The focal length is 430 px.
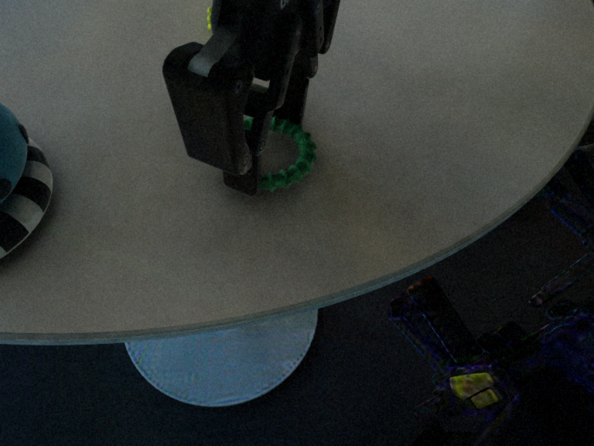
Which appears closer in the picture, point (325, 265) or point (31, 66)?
point (325, 265)

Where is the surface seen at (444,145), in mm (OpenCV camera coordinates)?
(106, -55, 308)

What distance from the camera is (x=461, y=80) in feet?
1.160

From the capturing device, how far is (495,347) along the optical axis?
30.8cm

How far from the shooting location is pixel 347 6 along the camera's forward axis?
401mm

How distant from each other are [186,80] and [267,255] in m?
0.115

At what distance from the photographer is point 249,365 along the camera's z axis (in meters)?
1.230

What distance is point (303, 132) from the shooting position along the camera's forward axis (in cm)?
28.0

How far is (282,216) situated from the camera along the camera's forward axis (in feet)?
0.854

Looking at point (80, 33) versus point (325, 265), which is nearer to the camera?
point (325, 265)

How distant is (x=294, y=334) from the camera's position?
1.294 metres

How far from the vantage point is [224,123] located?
16.7 centimetres

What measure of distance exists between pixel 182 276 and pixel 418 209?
0.493 feet

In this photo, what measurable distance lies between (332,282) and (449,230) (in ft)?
0.278

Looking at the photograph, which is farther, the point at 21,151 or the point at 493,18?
the point at 493,18

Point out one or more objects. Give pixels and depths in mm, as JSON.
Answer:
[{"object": "green ring", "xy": [276, 181], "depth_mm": 255}]

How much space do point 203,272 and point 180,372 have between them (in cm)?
108.0

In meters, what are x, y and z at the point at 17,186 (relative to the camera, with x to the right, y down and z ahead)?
(-0.147, -0.019, 0.224)
